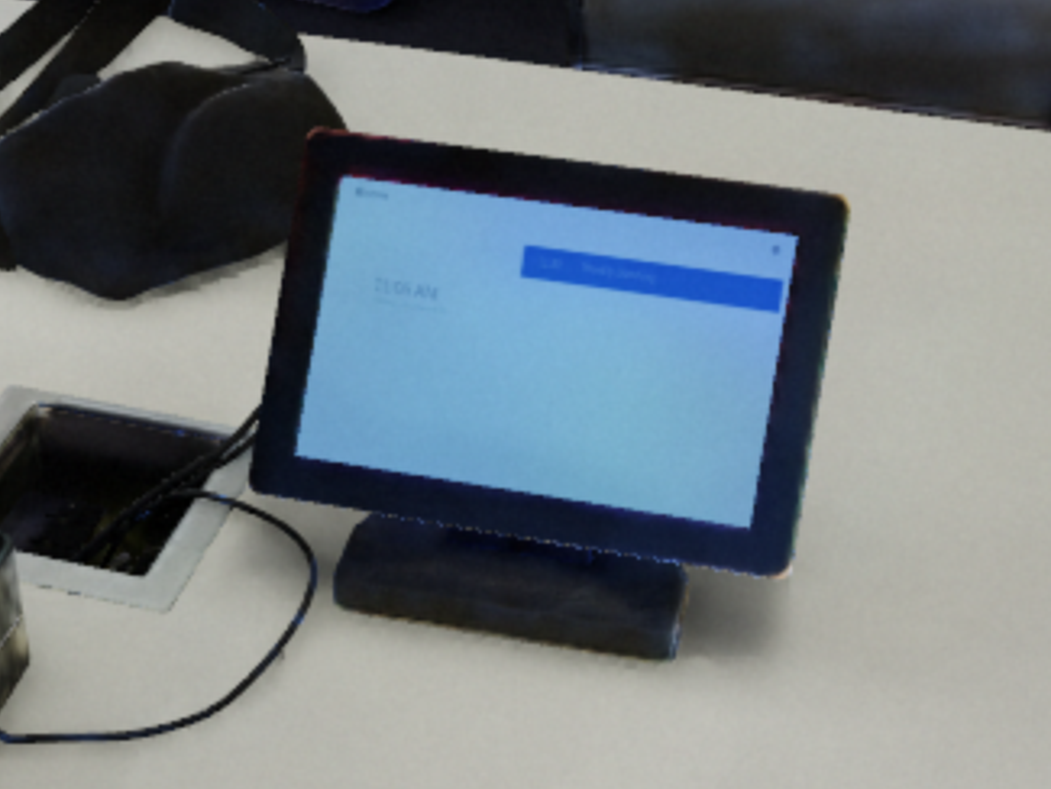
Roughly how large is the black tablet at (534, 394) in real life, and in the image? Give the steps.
True size ≈ 25.8 cm
Edges: (269, 351), (811, 439)
Size in the image = √((811 - 269)² + (439 - 351)²) = 549 px
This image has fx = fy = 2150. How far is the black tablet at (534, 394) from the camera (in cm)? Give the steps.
Distance from the camera = focal length · true size / size in the image = 2150 · 25.8 / 549 = 101.0 cm
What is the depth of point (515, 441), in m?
1.006
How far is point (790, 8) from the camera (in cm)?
176.8
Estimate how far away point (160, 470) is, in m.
1.177
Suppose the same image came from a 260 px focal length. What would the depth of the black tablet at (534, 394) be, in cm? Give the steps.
Distance from the camera = focal length · true size / size in the image = 260 · 25.8 / 549 = 12.2 cm
